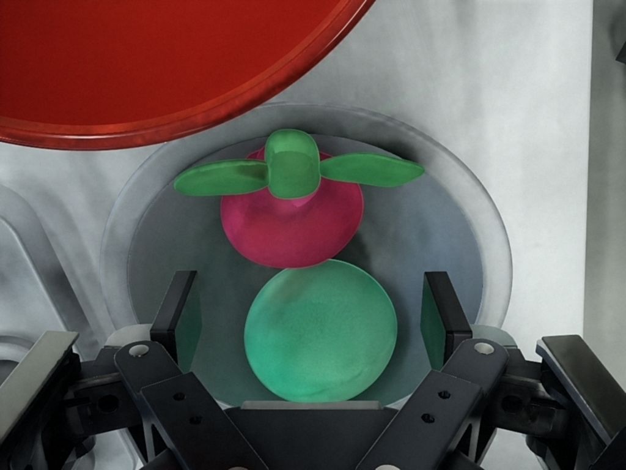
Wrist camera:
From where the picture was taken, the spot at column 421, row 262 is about 30 cm away.
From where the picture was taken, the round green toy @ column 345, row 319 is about 27 cm away.
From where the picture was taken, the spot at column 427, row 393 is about 14 cm away.
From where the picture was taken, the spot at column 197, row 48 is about 16 cm away.
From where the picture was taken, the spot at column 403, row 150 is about 23 cm away.
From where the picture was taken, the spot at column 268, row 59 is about 14 cm away.
